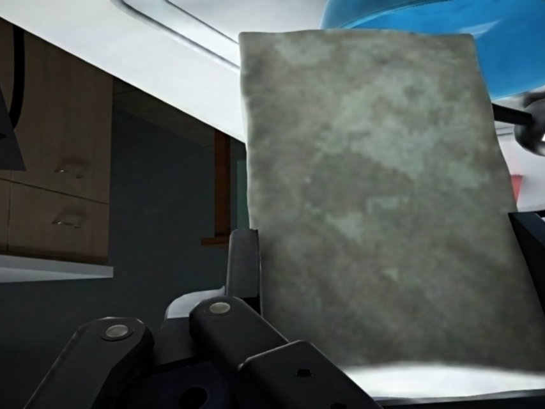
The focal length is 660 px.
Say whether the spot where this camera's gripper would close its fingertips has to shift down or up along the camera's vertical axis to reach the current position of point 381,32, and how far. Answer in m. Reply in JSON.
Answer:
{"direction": "up", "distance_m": 0.062}

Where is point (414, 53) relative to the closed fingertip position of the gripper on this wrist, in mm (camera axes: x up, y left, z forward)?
(55, -14, 22)

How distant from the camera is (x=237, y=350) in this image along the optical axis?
10.7 centimetres

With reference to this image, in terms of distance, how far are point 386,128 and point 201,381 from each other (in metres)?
0.090

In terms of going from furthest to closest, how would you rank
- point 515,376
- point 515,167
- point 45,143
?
point 45,143 > point 515,167 > point 515,376

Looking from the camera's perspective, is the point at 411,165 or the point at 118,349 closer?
the point at 118,349

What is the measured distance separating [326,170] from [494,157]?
4.3cm

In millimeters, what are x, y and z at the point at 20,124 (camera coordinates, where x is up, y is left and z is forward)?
(230, 730, 1897)

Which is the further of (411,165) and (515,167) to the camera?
(515,167)

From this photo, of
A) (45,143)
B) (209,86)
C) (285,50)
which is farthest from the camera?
(45,143)

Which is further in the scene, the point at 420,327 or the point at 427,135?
the point at 427,135

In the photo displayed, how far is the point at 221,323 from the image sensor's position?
115 millimetres

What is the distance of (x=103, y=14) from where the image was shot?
31.8 cm

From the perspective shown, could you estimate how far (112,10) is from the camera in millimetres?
314

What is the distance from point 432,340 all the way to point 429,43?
9.6 cm

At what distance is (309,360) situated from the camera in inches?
3.83

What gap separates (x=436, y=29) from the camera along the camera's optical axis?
31.9cm

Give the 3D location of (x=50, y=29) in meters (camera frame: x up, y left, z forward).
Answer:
(0.089, 0.113, 0.332)

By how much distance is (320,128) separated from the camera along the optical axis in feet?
0.581

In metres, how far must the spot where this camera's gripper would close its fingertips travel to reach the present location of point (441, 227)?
0.019

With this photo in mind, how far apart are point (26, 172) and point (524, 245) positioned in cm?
191.6

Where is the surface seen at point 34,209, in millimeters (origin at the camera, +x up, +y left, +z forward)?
(-16, 696, 1922)

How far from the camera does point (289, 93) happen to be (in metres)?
0.186

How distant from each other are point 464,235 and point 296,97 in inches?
2.36

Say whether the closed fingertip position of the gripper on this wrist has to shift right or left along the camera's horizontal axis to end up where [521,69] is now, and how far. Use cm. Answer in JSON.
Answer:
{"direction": "right", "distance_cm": 8.8}

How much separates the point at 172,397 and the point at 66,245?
2.013 m

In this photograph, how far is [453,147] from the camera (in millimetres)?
174
